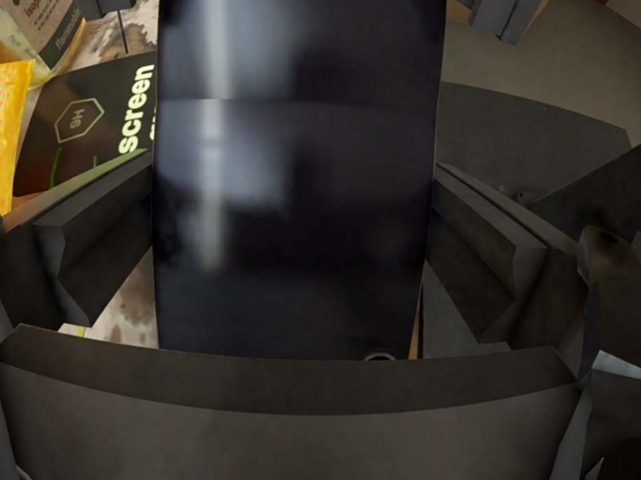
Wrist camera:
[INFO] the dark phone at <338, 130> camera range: 0.08 m
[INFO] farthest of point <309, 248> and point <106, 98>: point <106, 98>
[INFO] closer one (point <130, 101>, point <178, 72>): point <178, 72>
